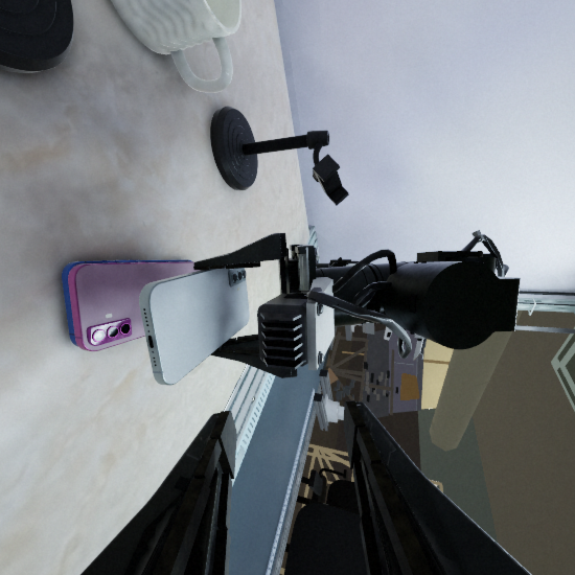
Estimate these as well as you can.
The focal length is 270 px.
The estimated depth of the black phone stand @ (229, 137) from the camera is 39.5 cm.
Point (499, 161) sits deeper in the scene than the mug @ (152, 1), by 42.7 cm.
The camera is separated from point (106, 163) by 25.0 cm.
The distance from point (372, 544) to the black phone stand @ (229, 137) is 44.0 cm.
In camera coordinates, point (136, 42) has a depth of 27.8 cm.
The photo places point (118, 364) at a depth of 26.1 cm.
Going straight from the mug @ (152, 1) to point (41, 284) covers 25.1 cm.
